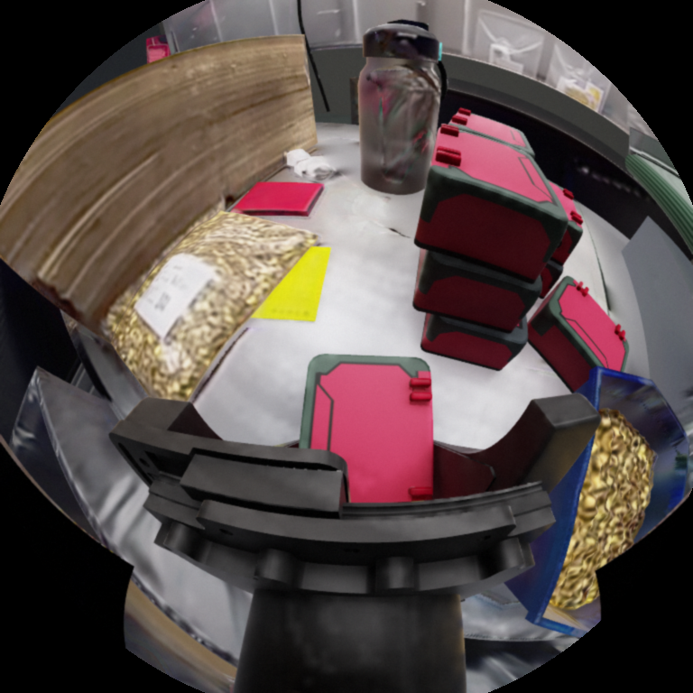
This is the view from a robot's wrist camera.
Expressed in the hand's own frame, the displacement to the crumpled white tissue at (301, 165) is 0.10 meters to the left, 0.22 meters up and 0.30 meters forward.
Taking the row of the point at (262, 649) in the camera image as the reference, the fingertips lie above it.
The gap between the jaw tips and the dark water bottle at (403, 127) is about 0.31 meters.
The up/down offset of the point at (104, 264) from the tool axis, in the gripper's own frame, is 0.12 meters up.
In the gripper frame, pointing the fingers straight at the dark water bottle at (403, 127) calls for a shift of 0.04 meters to the right and 0.24 meters up.
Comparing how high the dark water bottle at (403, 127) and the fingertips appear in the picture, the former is higher.
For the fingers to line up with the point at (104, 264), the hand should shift 0.26 meters to the left.
